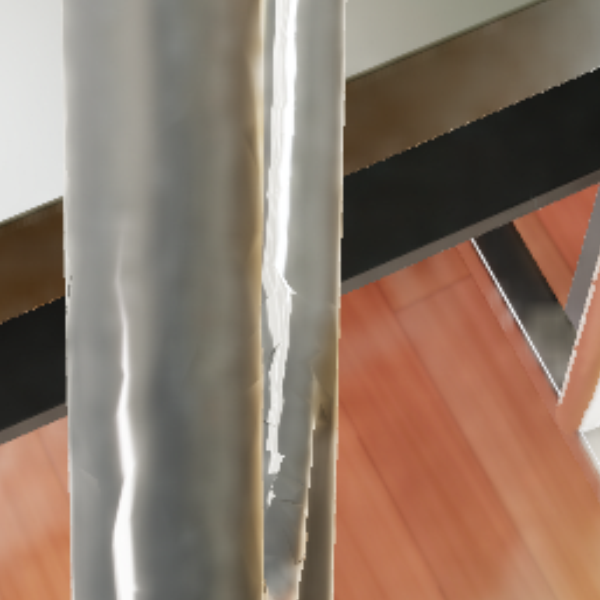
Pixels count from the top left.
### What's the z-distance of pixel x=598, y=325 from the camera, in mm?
Approximately 558 millimeters.

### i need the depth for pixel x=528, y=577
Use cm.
Roughly 76.5 centimeters.

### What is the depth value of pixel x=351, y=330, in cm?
Estimated at 83.0 centimeters.

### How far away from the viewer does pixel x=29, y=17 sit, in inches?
Estimated at 15.0 inches.

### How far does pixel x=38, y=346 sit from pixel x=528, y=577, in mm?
My estimate is 314 millimeters.

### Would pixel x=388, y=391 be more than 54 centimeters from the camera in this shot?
Yep

